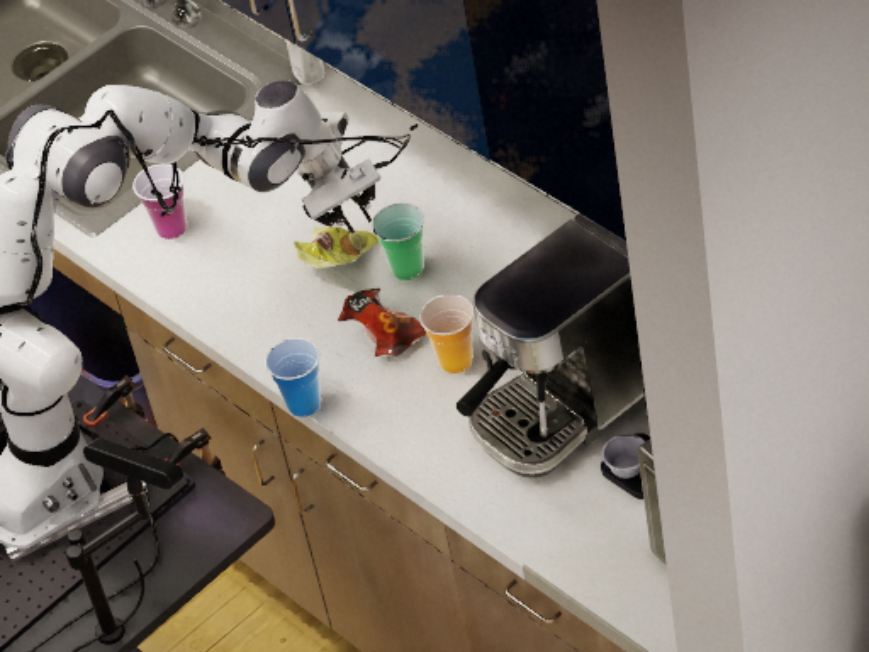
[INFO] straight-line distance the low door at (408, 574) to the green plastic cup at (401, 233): 0.60 metres.
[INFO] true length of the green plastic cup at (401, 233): 0.13 metres.
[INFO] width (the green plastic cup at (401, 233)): 0.08 metres.
